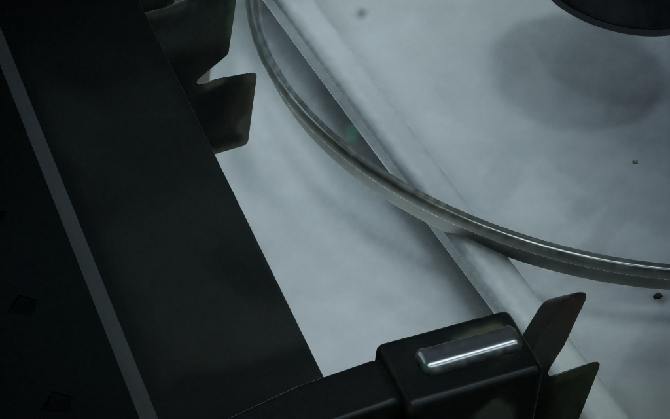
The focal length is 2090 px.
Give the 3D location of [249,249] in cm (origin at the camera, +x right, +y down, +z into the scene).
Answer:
(-1.7, 0.8, 41.8)

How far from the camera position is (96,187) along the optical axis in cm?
43.0

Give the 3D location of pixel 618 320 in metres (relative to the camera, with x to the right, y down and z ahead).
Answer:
(0.086, 0.034, 0.630)

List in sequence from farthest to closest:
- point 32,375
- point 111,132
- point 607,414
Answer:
point 607,414 > point 111,132 > point 32,375

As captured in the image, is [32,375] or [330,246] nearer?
[32,375]

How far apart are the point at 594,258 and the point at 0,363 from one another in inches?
10.45

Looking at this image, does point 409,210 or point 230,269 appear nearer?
point 230,269

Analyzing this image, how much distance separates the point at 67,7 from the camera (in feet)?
1.559

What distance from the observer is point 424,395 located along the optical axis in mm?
332

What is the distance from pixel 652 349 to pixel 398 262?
8.4cm

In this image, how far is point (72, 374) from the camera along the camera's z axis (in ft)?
1.222

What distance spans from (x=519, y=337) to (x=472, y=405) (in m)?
0.015

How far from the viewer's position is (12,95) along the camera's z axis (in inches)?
16.95

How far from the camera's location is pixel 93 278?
401 millimetres

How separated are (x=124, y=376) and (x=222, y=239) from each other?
0.175ft

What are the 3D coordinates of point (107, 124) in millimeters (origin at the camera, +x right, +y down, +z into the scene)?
(-48, -18, 445)

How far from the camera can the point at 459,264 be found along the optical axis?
64.6cm

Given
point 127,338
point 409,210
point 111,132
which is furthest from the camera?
point 409,210

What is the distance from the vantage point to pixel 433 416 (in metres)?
0.334

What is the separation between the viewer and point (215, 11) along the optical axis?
534mm

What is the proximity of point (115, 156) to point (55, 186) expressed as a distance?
2.3 cm

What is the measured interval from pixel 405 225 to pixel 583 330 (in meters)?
0.071

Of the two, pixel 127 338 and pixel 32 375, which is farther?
pixel 127 338
